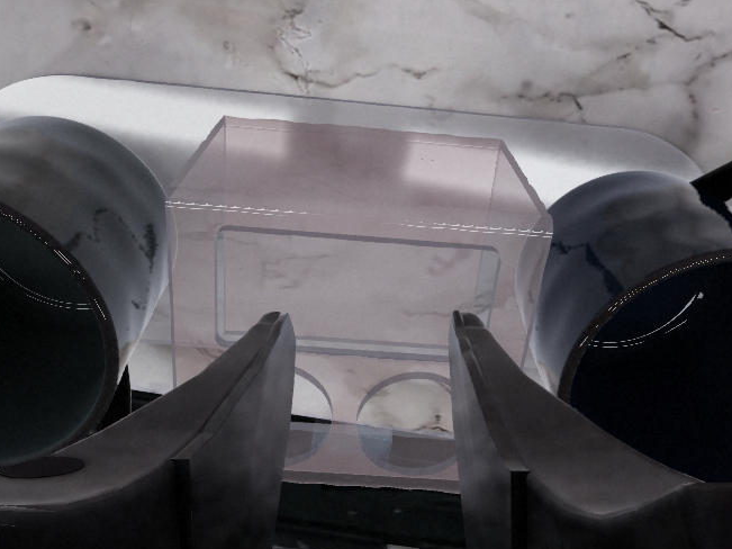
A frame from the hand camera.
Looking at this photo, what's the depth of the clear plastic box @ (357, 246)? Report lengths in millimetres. About 268 mm from the camera.
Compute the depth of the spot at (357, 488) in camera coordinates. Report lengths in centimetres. About 33.1 cm from the camera.
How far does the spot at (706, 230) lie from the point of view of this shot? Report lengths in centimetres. Depth: 19.4 cm.
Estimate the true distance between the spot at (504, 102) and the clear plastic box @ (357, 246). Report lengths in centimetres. About 7.7 cm.
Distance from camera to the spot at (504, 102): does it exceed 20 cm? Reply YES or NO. YES
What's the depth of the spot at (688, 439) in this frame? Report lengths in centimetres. 24.0 cm, roughly.
